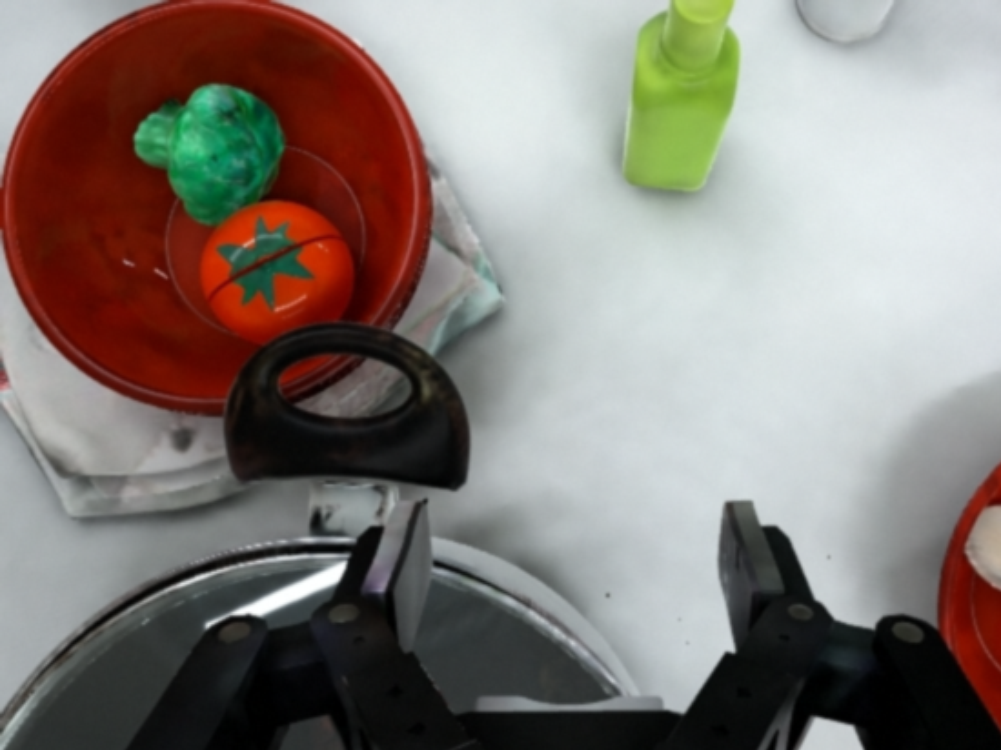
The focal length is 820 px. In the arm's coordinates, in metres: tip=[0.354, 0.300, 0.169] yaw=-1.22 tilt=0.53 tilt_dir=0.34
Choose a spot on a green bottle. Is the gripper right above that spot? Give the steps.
Green bottle: at (670, 153)
Where the gripper would land: (574, 501)
Offset right in the image ≈ 0.040 m
Offset up in the image ≈ 0.146 m
Image right, in the arm's axes = (cos(yaw), sin(yaw)) = (cos(-1.22), sin(-1.22)) = (0.344, -0.939)
Image up, in the arm's axes = (-sin(yaw), cos(yaw)) = (0.939, 0.344)
Move = offset right × image right + offset up × image up = 0.040 × (0.344, -0.939) + 0.146 × (0.939, 0.344) = (0.151, 0.013) m
New position = tip + move = (0.354, 0.300) + (0.151, 0.013) = (0.505, 0.313) m
Distance to move = √(0.151² + 0.013²) = 0.152 m
Lined up (within 0.02 m)? 0.152 ≥ 0.02, so no
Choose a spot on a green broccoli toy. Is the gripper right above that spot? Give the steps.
Green broccoli toy: at (261, 113)
Where the gripper would land: (574, 501)
Offset right in the image ≈ -0.128 m
Offset up in the image ≈ 0.157 m
Image right, in the arm's axes = (cos(yaw), sin(yaw)) = (cos(-1.22), sin(-1.22)) = (0.344, -0.939)
Image up, in the arm's axes = (-sin(yaw), cos(yaw)) = (0.939, 0.344)
Move = offset right × image right + offset up × image up = -0.128 × (0.344, -0.939) + 0.157 × (0.939, 0.344) = (0.103, 0.174) m
New position = tip + move = (0.354, 0.300) + (0.103, 0.174) = (0.457, 0.474) m
Distance to move = √(0.103² + 0.174²) = 0.202 m
Lined up (within 0.02 m)? 0.202 ≥ 0.02, so no
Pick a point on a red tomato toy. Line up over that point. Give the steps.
Red tomato toy: at (283, 228)
Where the gripper would land: (574, 501)
Offset right in the image ≈ -0.114 m
Offset up in the image ≈ 0.107 m
Image right, in the arm's axes = (cos(yaw), sin(yaw)) = (cos(-1.22), sin(-1.22)) = (0.344, -0.939)
Image up, in the arm's axes = (-sin(yaw), cos(yaw)) = (0.939, 0.344)
Move = offset right × image right + offset up × image up = -0.114 × (0.344, -0.939) + 0.107 × (0.939, 0.344) = (0.061, 0.144) m
New position = tip + move = (0.354, 0.300) + (0.061, 0.144) = (0.415, 0.444) m
Distance to move = √(0.061² + 0.144²) = 0.156 m
Already lined up (within 0.02 m)? 0.156 ≥ 0.02, so no
